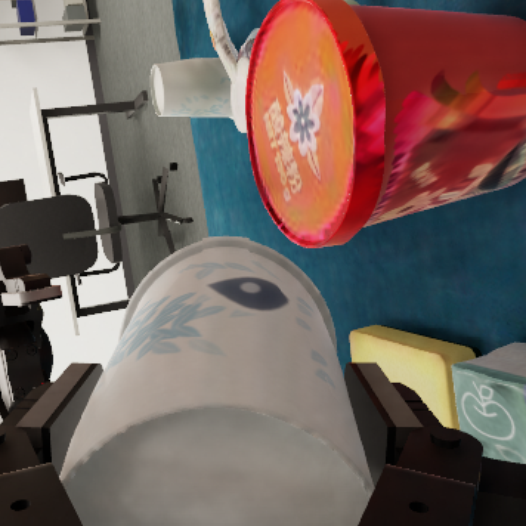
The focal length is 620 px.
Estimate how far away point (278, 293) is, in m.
0.142
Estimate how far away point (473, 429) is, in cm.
32.5
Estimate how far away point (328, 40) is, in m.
0.256
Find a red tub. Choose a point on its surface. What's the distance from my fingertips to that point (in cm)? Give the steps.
Where the fingertips would meet: pixel (222, 401), depth ≈ 15.1 cm
Red tub: pixel (466, 92), depth ≈ 26.7 cm
Forward = object depth − fingertip depth = 26.7 − 15.1 = 11.6 cm
Right of the fingertips ≈ 10.8 cm
Down from the fingertips ≈ -11.0 cm
Straight-line distance = √(forward² + right² + down²) = √(11.6² + 10.8² + (-11.0)²) = 19.3 cm
